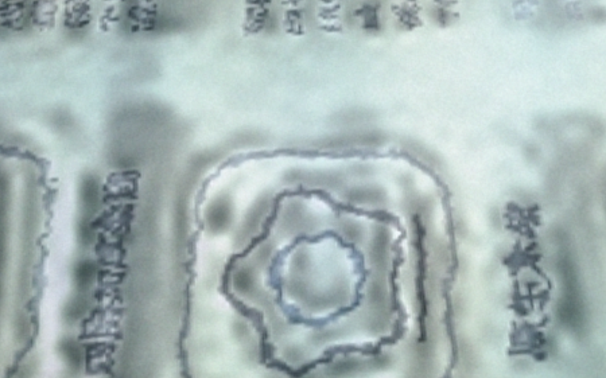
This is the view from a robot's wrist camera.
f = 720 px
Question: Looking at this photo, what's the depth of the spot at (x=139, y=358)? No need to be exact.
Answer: 9 cm

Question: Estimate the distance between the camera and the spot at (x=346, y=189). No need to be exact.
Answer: 9 cm

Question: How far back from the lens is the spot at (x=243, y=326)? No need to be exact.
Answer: 9 cm

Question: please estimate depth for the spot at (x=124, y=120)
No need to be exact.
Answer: 10 cm

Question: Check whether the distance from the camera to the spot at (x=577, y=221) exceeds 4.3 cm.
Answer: yes

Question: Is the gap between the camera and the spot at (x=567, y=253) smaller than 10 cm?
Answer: yes

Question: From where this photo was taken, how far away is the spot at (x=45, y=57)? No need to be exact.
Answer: 10 cm

